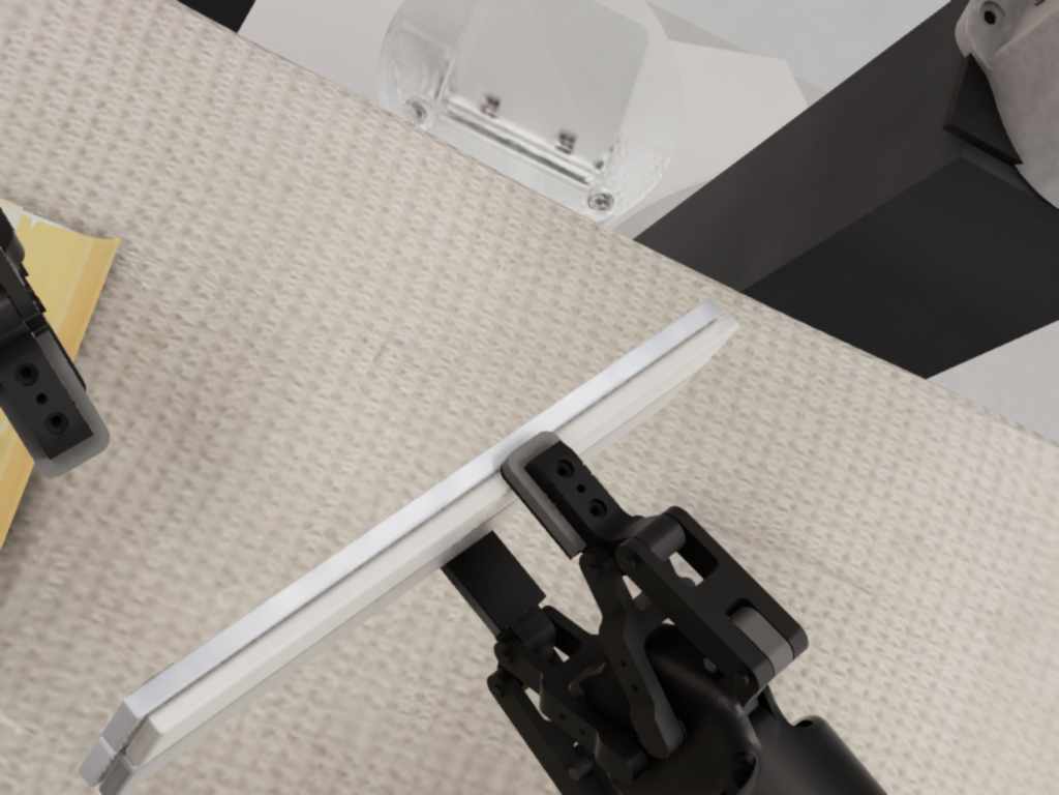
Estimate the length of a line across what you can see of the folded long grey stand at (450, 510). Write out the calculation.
Actual size: about 26.4 cm
Opposite edges: (82, 776), (723, 314)
Size in pixels = sqrt((723 - 82)^2 + (776 - 314)^2) = 790 px
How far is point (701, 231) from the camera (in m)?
1.404
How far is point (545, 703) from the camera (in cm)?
64.4
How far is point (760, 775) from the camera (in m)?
0.587
